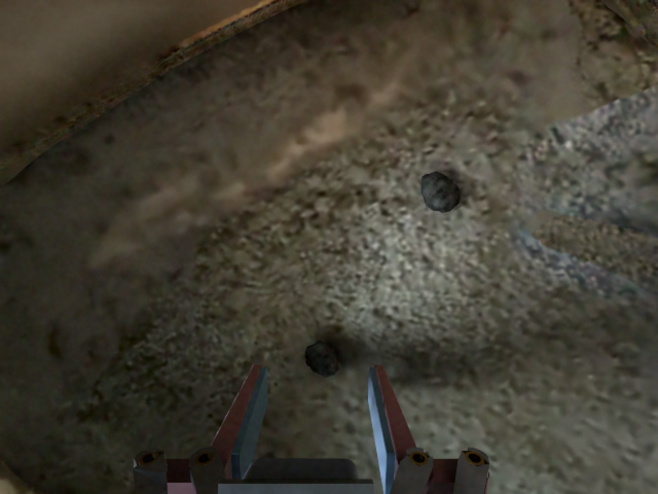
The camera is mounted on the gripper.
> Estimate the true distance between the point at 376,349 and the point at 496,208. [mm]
It's about 100 millimetres.
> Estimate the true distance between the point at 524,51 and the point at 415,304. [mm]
It's about 143 millimetres.
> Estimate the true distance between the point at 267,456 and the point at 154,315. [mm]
It's about 110 millimetres.
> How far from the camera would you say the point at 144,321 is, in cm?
I'd say 21.4 centimetres.
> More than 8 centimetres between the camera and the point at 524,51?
yes
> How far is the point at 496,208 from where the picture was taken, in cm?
The depth is 19.4 centimetres.
